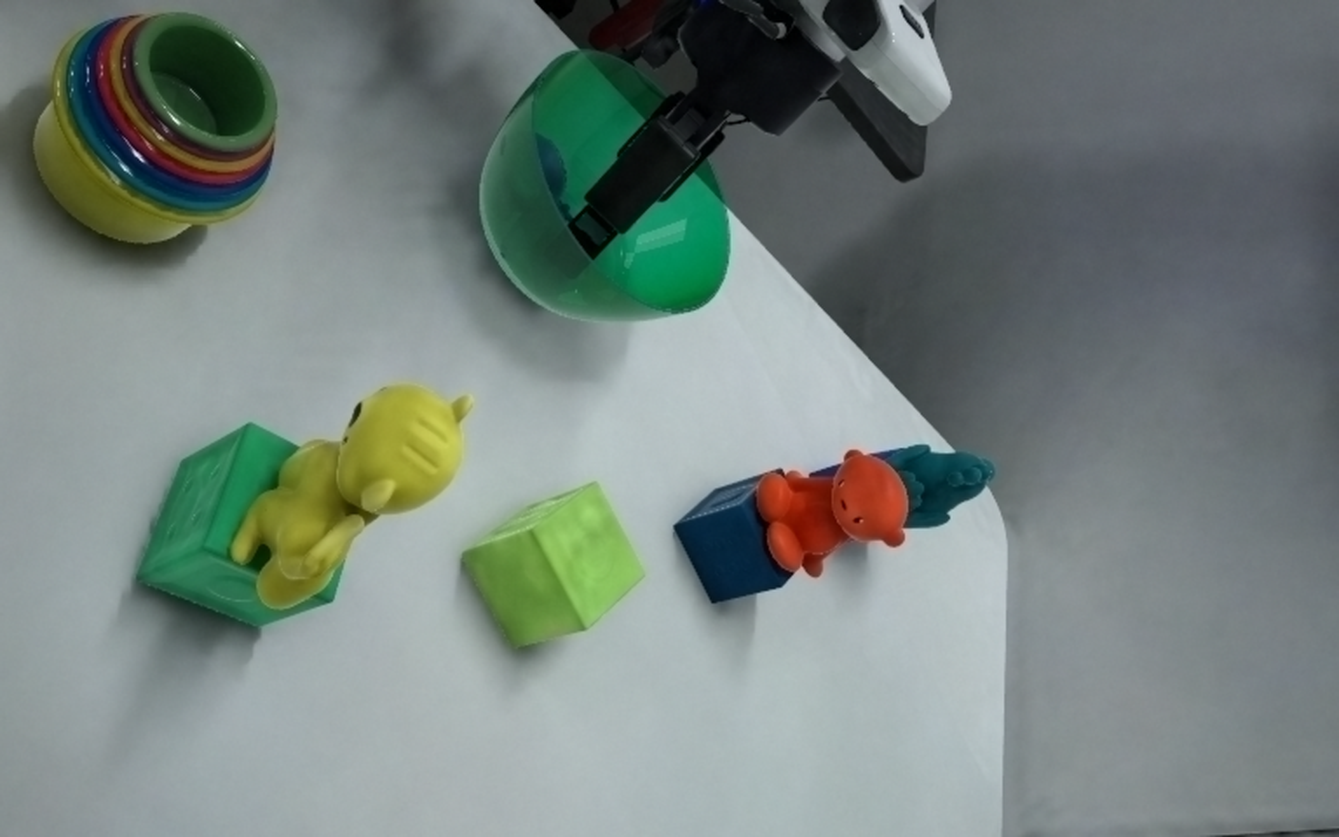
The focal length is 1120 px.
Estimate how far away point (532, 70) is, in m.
0.69
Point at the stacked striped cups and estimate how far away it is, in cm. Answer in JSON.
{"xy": [68, 154], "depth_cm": 42.1}
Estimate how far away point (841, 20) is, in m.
0.50
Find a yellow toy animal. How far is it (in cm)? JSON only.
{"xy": [340, 483], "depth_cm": 38.0}
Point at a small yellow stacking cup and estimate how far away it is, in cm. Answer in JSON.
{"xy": [210, 164], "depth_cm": 41.7}
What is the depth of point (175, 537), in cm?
41.4
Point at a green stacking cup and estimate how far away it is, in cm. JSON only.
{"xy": [224, 108], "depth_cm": 45.1}
